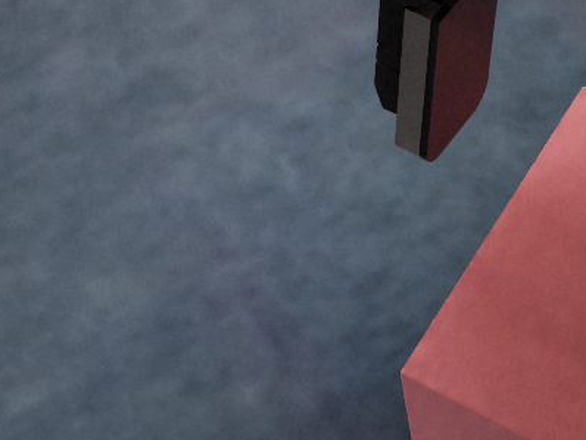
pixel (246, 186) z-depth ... 0.56 m.
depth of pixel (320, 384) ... 0.53 m.
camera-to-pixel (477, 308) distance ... 0.46 m.
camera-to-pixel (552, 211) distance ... 0.47 m.
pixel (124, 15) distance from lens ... 0.58 m.
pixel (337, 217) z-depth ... 0.55 m.
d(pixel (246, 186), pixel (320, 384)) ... 0.05 m.
